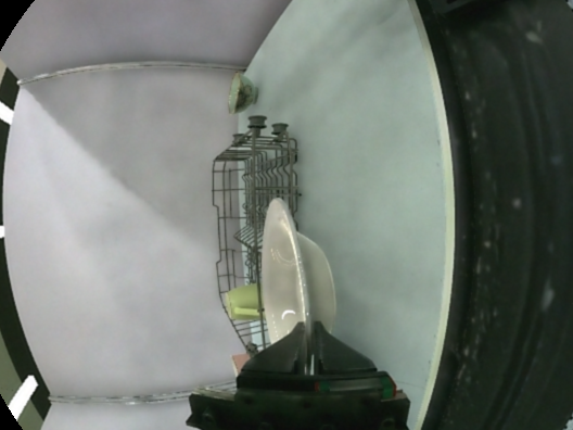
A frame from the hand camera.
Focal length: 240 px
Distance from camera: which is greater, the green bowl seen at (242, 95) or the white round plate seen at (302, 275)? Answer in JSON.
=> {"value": "green bowl"}
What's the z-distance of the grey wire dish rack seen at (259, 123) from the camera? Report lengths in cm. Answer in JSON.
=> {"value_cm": 34.1}
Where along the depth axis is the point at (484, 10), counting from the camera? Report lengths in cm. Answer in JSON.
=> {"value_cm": 9.9}
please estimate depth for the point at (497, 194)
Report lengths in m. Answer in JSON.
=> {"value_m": 0.127}
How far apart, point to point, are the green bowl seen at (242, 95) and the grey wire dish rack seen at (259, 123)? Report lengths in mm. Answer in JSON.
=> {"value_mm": 280}
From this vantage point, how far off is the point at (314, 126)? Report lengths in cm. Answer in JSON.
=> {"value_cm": 35.5}
